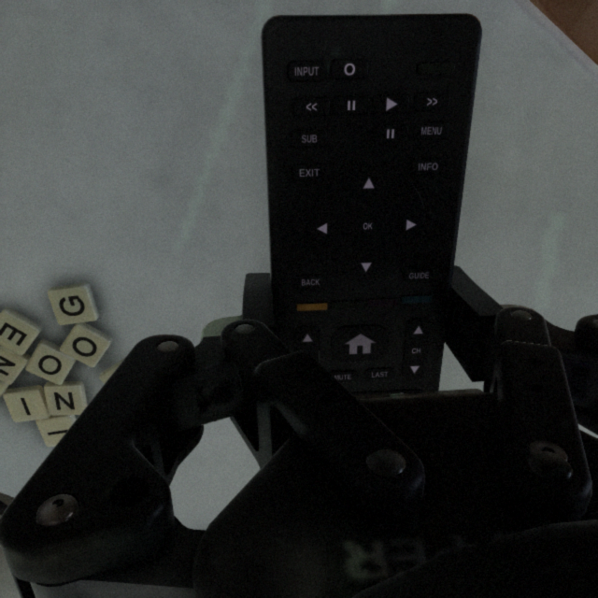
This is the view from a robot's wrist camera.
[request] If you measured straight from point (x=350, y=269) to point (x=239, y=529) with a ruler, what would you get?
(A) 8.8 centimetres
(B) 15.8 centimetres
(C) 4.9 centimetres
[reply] (A)
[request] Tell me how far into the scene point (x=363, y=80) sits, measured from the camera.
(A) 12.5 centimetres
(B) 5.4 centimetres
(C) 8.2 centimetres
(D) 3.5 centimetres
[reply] (A)
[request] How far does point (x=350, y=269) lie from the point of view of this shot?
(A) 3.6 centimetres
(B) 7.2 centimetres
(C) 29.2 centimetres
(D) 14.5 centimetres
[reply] (D)
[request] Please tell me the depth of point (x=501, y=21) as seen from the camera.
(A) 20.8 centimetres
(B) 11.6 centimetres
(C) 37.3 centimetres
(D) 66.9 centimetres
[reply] (A)
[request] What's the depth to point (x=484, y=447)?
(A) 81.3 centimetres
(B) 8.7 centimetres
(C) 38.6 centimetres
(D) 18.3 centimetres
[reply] (B)
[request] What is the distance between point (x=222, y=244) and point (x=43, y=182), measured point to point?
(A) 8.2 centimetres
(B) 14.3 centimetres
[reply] (A)
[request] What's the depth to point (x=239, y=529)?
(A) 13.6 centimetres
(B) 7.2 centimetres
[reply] (B)
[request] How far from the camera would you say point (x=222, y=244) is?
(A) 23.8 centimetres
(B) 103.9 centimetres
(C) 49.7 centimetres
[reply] (A)
